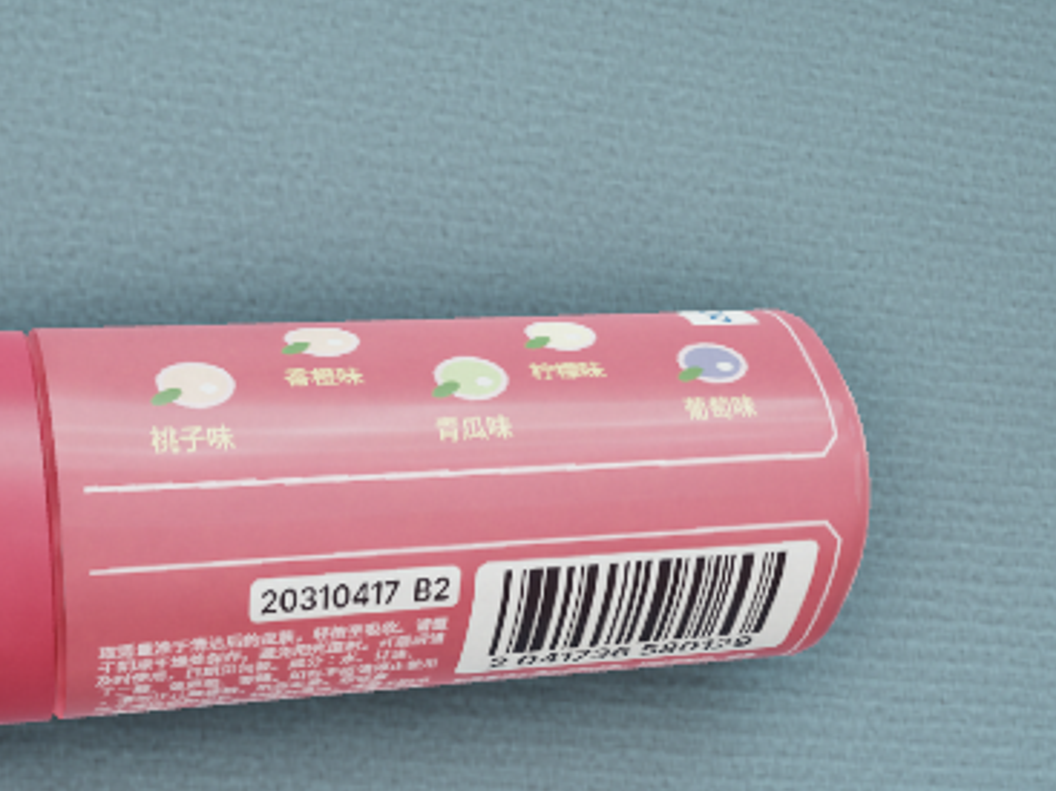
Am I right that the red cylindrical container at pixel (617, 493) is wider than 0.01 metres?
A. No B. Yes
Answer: B
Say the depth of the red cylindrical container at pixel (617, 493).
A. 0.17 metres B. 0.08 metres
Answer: A
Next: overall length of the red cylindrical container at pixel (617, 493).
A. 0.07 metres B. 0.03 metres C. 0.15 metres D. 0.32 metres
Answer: A
